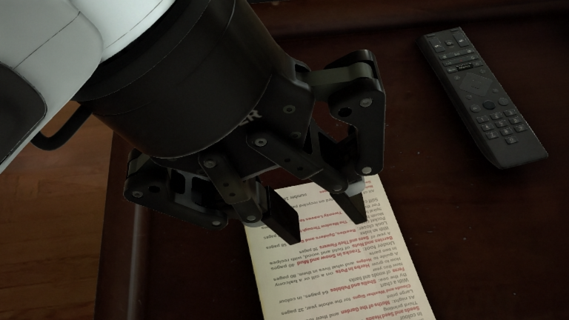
**Question:** What would you say the width of the remote seen at x=468, y=97 is (centimetres)? Roughly is fine. Just the number.
**Answer:** 5

**Question:** depth from camera for the remote seen at x=468, y=97
Give it in centimetres. Roughly is fine. Just the number.
**Answer:** 49

